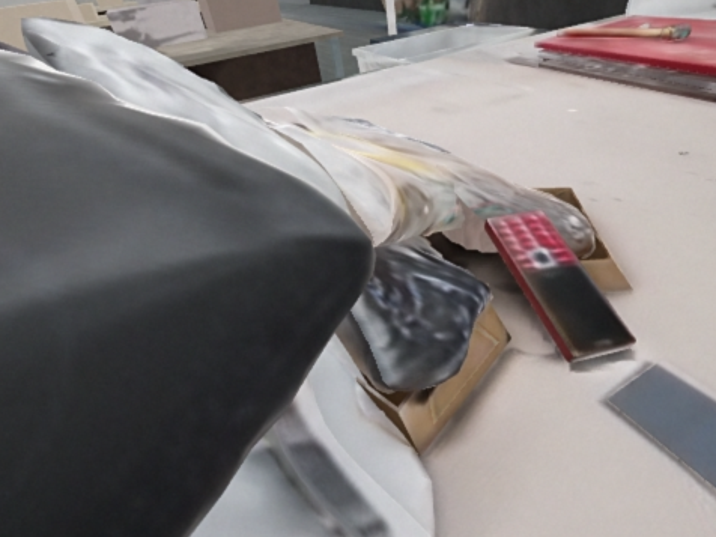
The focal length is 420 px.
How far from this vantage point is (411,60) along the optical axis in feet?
6.110

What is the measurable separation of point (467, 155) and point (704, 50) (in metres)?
0.602

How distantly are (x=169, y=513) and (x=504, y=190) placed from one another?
0.382m

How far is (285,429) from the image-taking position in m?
0.244

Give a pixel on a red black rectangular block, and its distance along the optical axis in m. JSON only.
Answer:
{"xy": [555, 297], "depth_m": 0.322}

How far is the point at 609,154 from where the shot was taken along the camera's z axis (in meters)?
0.561

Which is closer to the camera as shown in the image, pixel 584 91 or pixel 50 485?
pixel 50 485

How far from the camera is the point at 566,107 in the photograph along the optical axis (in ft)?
2.388

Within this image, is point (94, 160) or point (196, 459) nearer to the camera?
point (196, 459)

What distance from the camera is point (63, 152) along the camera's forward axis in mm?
196

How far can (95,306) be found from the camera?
5.70 inches

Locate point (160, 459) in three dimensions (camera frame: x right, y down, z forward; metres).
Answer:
(-0.052, 0.051, 0.125)

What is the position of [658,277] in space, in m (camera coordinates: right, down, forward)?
(0.278, 0.007, 0.362)

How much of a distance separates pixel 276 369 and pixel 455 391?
7.31 inches

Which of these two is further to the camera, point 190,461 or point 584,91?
point 584,91

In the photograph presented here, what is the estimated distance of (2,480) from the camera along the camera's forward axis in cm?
11.2

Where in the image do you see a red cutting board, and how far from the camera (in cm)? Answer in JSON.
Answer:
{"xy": [698, 48], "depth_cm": 76.6}

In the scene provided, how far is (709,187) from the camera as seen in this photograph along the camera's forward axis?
0.458m

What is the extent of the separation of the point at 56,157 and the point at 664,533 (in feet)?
1.149
